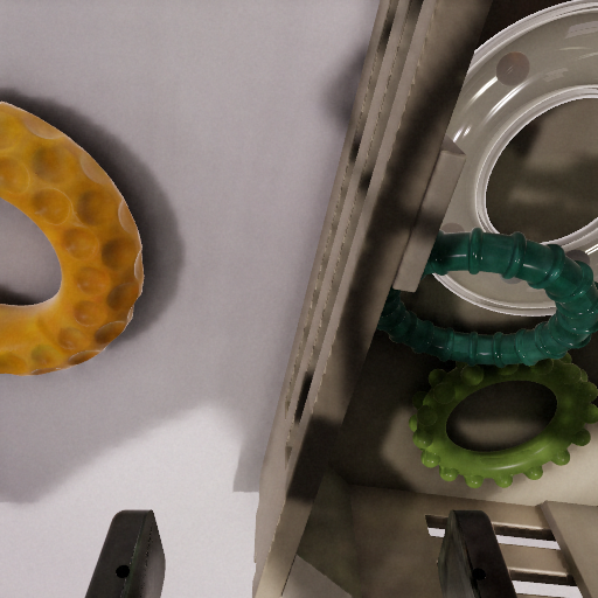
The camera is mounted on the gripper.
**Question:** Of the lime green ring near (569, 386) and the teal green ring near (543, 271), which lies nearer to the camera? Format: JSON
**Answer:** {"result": "teal green ring"}

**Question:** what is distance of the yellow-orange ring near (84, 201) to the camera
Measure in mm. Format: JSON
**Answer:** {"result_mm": 134}

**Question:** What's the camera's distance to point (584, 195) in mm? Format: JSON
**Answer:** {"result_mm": 153}

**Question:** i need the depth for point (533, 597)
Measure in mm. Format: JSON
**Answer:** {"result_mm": 197}

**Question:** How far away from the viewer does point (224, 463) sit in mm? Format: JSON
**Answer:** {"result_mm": 219}

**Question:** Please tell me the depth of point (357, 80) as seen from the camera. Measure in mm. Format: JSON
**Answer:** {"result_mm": 137}

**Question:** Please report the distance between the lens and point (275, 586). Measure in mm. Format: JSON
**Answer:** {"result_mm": 174}

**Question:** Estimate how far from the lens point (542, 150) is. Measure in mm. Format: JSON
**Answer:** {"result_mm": 145}

